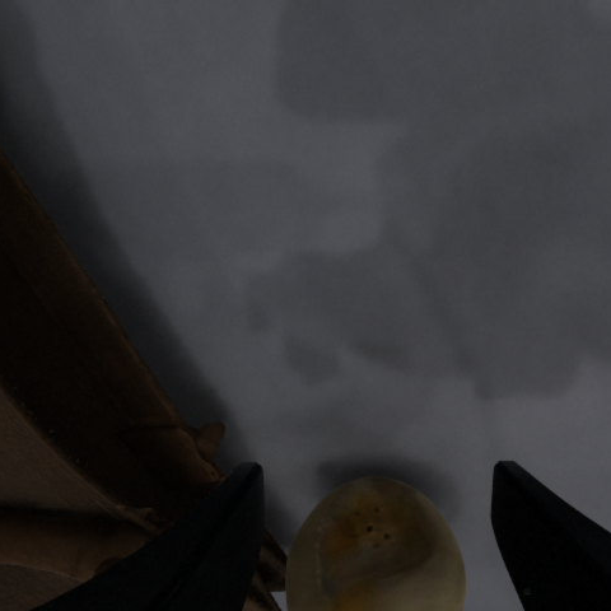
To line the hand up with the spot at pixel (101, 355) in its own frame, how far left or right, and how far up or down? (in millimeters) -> Left: 109 mm; up: 29 mm.
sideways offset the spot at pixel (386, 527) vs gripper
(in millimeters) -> Right: 5 mm.
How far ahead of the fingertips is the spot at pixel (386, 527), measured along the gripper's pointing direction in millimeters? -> About 34 mm.
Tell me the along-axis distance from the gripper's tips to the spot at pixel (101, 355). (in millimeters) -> About 44 mm.
